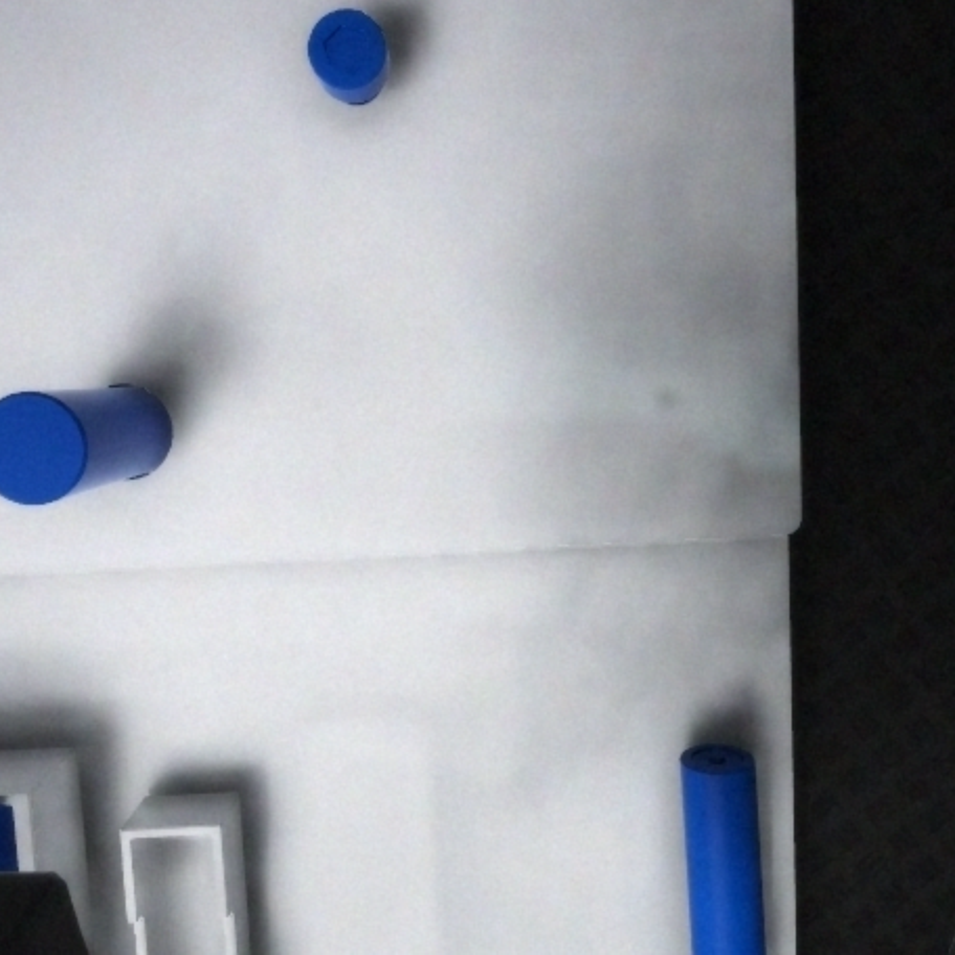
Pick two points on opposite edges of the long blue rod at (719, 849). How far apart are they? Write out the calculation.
Actual size: about 1.4 cm
Endpoints: (684, 852), (760, 847)
Size in pixels = sqrt((760 - 684)^2 + (852 - 847)^2) = 76 px
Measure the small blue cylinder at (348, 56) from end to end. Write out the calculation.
Actual size: about 1.3 cm
Endpoints: (307, 56), (389, 56)
Size in pixels = 389 - 307 = 82 px
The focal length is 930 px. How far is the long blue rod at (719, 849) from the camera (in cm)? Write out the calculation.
Depth = focal length * actual size / size in pixels = 930 * 1.4 / 76 = 17.1 cm
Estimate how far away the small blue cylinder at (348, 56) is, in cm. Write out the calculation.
Depth = focal length * actual size / size in pixels = 930 * 1.3 / 82 = 14.7 cm
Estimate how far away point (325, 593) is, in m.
0.180
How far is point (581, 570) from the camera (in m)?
0.180
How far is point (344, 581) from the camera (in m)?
0.180
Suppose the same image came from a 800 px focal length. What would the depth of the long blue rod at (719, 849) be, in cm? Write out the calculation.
Depth = focal length * actual size / size in pixels = 800 * 1.4 / 76 = 14.7 cm
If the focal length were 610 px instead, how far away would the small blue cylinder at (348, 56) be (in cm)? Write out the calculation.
Depth = focal length * actual size / size in pixels = 610 * 1.3 / 82 = 9.7 cm
